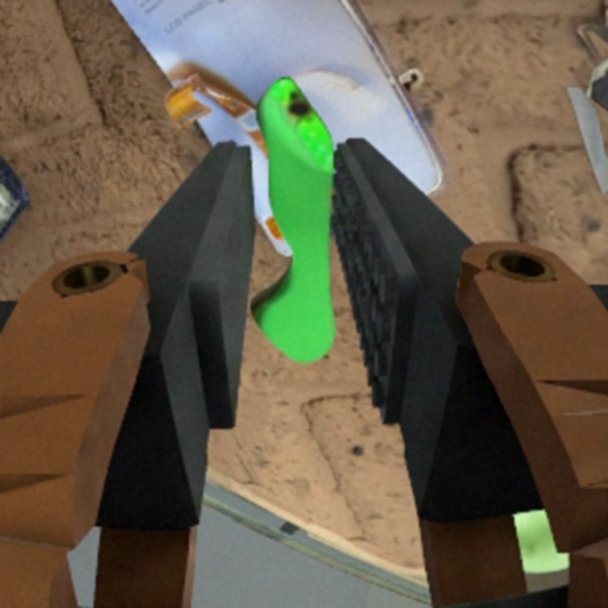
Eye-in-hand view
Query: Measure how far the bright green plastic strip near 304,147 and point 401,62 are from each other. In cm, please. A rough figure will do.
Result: Around 10 centimeters.
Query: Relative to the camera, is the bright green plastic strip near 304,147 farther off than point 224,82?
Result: no
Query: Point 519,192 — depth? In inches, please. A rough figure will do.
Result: Somewhere near 7 inches.
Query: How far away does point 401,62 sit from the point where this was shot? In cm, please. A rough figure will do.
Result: It's 17 centimeters away.
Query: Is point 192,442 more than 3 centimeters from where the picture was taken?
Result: yes
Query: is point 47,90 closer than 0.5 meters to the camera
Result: yes
